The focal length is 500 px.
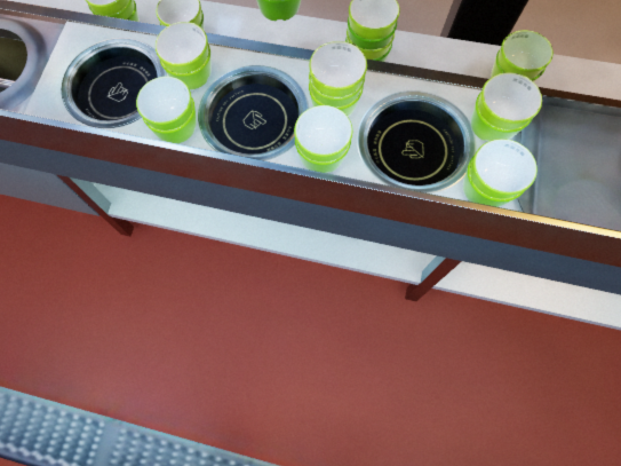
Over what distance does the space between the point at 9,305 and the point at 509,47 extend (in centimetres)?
173.0

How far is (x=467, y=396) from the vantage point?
161.0 centimetres

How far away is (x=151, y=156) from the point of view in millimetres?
1004

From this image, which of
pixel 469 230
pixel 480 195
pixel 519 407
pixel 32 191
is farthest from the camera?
pixel 519 407

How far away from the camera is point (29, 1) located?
131.4 cm

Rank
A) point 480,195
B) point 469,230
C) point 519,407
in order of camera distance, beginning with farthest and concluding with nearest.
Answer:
point 519,407, point 469,230, point 480,195

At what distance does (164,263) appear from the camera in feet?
5.650

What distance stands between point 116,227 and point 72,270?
0.238 metres

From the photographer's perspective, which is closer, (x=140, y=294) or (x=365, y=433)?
(x=365, y=433)

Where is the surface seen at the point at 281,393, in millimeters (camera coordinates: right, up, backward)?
(-94, -512, -1602)

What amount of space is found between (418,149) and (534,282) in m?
0.650

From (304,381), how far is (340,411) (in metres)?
0.141

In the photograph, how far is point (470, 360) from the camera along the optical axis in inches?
64.70

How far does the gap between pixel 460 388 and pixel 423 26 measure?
1.546 metres

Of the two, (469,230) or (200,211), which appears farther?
(200,211)

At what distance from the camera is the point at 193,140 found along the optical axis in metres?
1.055

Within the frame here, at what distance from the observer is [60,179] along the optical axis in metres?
1.296

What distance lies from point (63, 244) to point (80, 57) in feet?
2.772

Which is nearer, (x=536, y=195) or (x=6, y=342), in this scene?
(x=536, y=195)

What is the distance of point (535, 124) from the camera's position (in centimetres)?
105.5

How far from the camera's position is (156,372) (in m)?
1.613

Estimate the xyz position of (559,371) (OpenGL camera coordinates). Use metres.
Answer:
(0.774, -0.432, -1.638)

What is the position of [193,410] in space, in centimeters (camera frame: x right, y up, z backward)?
(-37.5, -56.6, -157.9)
